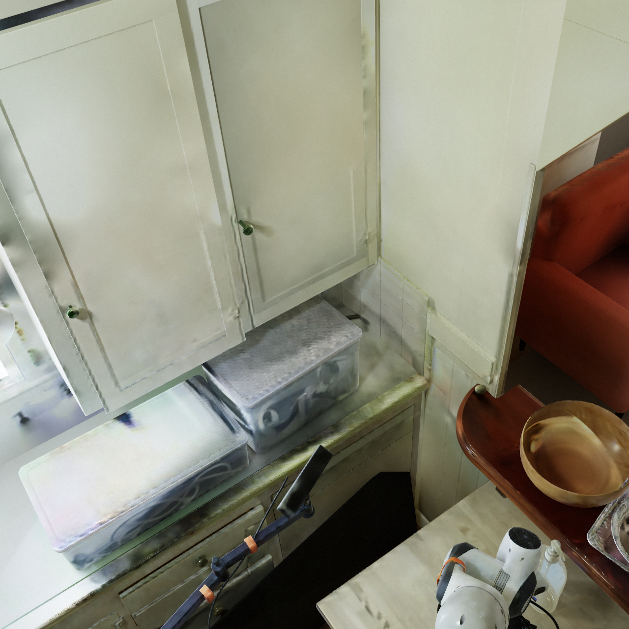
### Checking: how far is the large wooden bowl located at 570,449 from my camera right now, in feet?
6.0 feet.

### Find which of the flat storage box located at 136,457 and the surface at 356,502 lies farther from the camera.
The surface at 356,502.

### The surface at 267,436 is how far from the camera, in feet?
6.8 feet.

